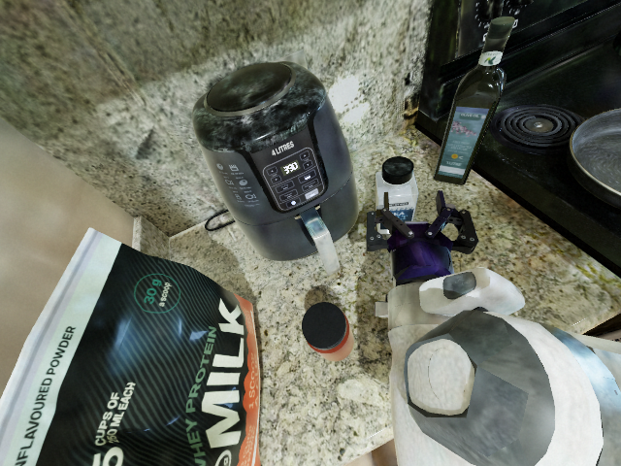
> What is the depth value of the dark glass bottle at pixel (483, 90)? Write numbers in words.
four hundred thirteen millimetres
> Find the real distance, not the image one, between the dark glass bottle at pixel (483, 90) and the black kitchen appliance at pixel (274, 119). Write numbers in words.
three hundred sixty-eight millimetres
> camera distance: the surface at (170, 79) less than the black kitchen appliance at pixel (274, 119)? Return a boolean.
false
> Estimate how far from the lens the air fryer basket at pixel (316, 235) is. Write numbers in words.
three hundred ninety-six millimetres
